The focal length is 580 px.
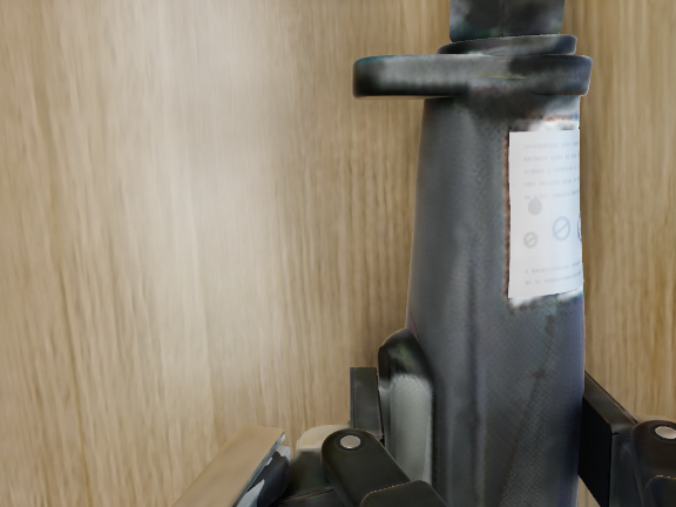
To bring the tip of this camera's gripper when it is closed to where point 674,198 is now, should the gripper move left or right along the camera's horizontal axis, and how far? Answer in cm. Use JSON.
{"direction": "right", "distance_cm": 6.2}

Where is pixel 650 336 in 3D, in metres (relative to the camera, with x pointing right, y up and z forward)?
(0.094, -0.025, 0.173)

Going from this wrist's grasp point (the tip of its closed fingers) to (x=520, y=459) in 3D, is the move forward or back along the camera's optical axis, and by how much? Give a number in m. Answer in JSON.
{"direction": "back", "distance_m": 0.030}

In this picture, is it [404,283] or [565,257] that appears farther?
[404,283]

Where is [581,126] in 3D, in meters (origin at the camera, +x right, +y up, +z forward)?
(0.070, 0.036, 0.166)

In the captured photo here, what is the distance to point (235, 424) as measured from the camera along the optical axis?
0.189 m

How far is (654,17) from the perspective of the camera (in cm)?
16.0

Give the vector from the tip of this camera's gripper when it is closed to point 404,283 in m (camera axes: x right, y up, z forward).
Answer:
(-0.015, 0.030, 0.012)

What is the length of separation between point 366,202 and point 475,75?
0.064 meters

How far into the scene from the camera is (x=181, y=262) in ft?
0.597

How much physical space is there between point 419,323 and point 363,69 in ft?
0.193

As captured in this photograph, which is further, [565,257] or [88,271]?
[88,271]

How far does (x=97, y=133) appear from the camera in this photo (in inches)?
7.01

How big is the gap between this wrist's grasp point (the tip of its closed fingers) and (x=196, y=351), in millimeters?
84

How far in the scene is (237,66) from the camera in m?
0.172

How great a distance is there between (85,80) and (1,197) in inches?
1.83

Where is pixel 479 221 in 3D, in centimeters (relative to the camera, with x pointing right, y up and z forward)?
(3.0, 0.7, 12.1)

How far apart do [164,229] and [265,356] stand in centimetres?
5.1

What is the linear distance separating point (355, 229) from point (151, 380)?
0.083m

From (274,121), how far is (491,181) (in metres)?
0.078

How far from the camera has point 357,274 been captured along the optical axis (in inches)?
7.00

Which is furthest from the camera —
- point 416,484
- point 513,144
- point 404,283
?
point 404,283

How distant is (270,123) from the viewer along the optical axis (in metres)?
0.173

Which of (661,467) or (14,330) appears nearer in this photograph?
(661,467)

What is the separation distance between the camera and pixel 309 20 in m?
0.168

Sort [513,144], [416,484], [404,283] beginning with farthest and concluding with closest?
[404,283], [513,144], [416,484]

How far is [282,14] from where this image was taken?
0.168m
